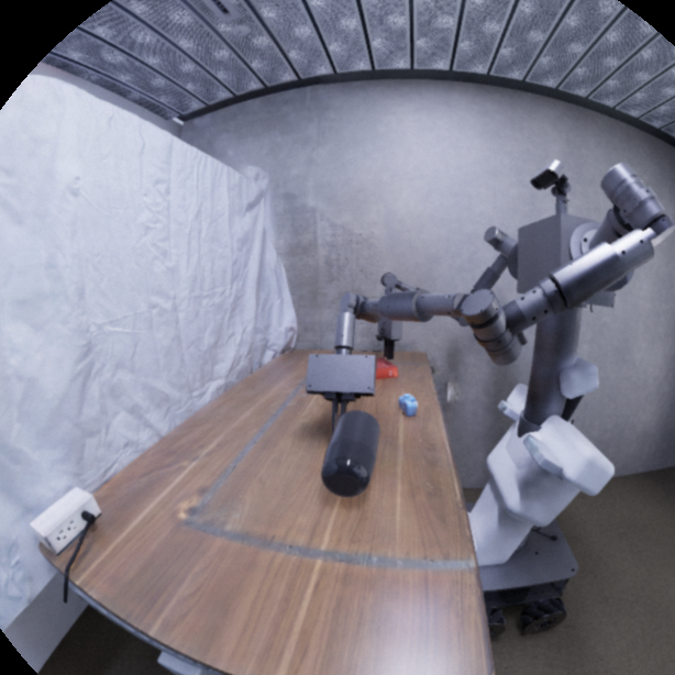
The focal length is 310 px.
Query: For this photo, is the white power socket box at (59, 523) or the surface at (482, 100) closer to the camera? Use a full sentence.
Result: Of the white power socket box at (59, 523) and the surface at (482, 100), the lower depth value goes to the white power socket box at (59, 523).
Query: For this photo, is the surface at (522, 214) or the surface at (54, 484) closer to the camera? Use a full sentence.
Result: Of the surface at (522, 214) and the surface at (54, 484), the lower depth value goes to the surface at (54, 484).
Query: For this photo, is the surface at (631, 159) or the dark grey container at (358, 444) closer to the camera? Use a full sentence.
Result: Of the surface at (631, 159) and the dark grey container at (358, 444), the lower depth value goes to the dark grey container at (358, 444).
